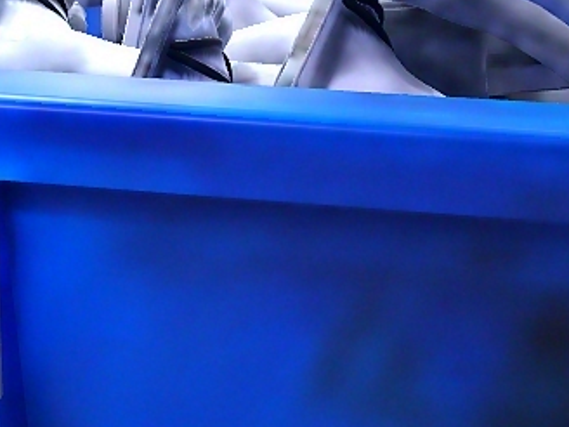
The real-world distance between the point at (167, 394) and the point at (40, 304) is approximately 0.046 meters.
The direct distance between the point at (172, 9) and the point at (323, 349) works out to 0.109 meters.
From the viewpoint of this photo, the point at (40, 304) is 0.438 meters away.
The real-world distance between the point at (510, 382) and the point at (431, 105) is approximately 0.089 meters.
